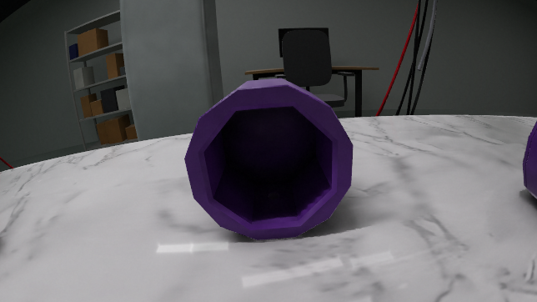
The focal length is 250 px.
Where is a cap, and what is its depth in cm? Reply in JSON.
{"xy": [295, 148], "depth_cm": 9.2}
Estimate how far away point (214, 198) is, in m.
0.07
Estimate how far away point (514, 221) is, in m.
0.07
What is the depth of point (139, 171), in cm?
13.3
